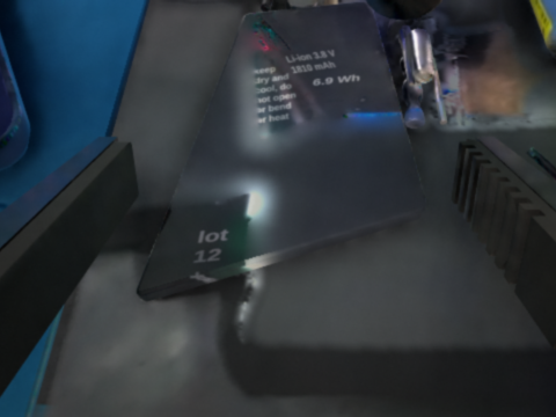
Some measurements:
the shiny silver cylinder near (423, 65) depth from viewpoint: 4.5 in
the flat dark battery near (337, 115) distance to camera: 4.7 in
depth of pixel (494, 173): 3.1 in
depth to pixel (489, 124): 4.8 in
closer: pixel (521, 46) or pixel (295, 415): Pixel (295, 415)
